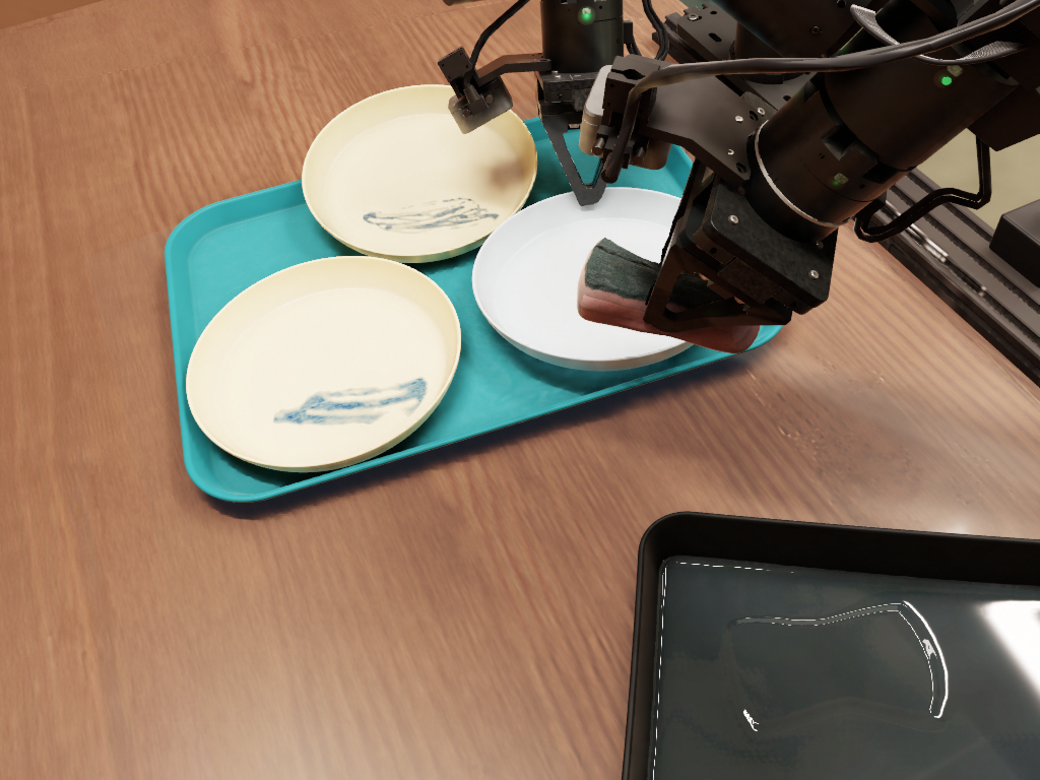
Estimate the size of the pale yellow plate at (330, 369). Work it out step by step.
Real size ≈ 18.5 cm
Edge pixels: (191, 409), (459, 320)
Size in the image = √((459 − 191)² + (409 − 320)²) = 282 px
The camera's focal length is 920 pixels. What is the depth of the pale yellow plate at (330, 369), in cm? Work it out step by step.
Depth = focal length × real size / size in the image = 920 × 18.5 / 282 = 60.4 cm
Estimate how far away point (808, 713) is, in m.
0.449
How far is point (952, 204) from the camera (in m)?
0.662
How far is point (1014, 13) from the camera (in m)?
0.253
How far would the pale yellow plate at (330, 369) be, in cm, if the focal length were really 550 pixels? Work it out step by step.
Depth = focal length × real size / size in the image = 550 × 18.5 / 282 = 36.1 cm
